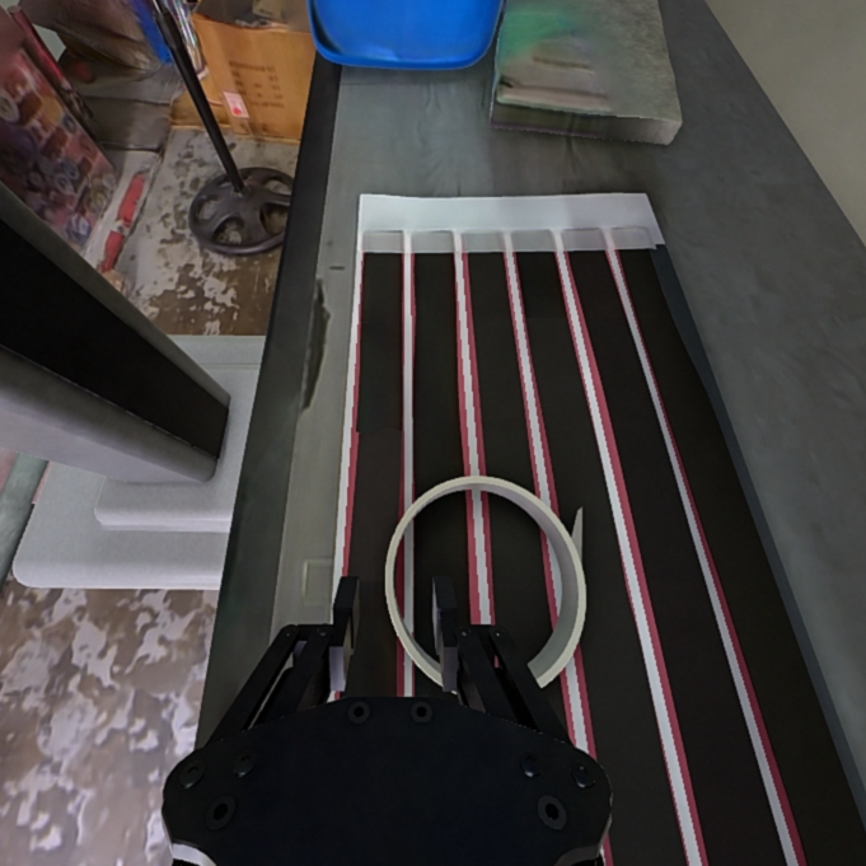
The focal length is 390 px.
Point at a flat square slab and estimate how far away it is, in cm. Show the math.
Position in the image: (598, 80)
Edges: (496, 51), (671, 67)
Apparent span = sqrt((671 - 496)^2 + (67 - 51)^2) = 176 px
Real span: about 15.1 cm
Depth = focal length * real span / apparent span = 390 * 15.1 / 176 = 33.5 cm
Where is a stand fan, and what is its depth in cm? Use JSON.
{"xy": [229, 186], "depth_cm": 138.8}
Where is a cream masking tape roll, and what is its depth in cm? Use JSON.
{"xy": [576, 609], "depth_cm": 15.8}
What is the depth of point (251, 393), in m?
0.725
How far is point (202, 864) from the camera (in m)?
0.068
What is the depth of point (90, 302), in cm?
39.5
